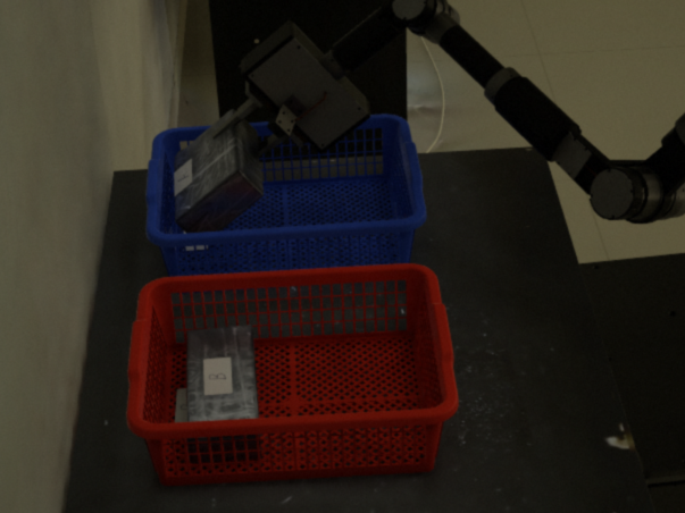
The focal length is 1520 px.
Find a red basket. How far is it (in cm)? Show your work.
Location: (144, 392)
Edges: (129, 383), (453, 365)
Apparent span = sqrt((453 - 129)**2 + (383 - 365)**2) = 324 px
Physical span ~ 34.0 cm
Distance = focal length * physical span / apparent span = 1520 * 34.0 / 324 = 159.5 cm
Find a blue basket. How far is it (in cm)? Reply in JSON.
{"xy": [160, 205], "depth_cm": 190.0}
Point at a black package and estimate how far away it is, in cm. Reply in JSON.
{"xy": [209, 170], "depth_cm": 188.2}
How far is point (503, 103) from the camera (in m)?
1.765
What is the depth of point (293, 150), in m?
3.424
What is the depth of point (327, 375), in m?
1.727
